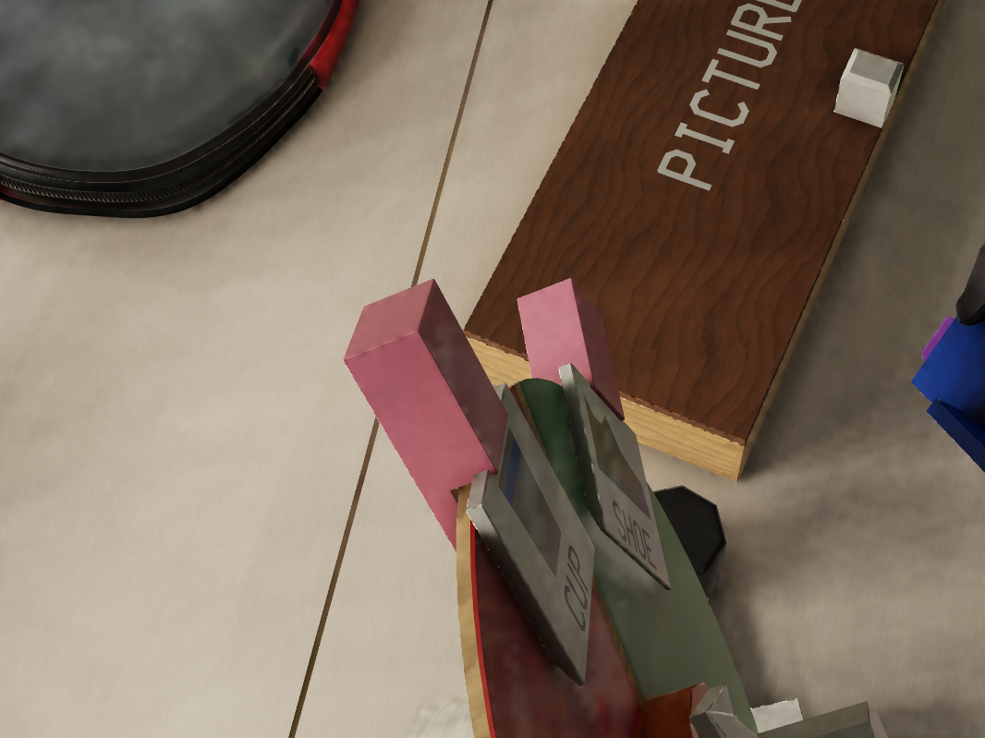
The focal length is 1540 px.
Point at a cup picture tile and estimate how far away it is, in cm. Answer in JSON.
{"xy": [471, 434], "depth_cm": 29.0}
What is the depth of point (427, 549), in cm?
52.6
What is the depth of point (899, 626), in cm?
50.5
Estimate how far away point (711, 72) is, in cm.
55.9
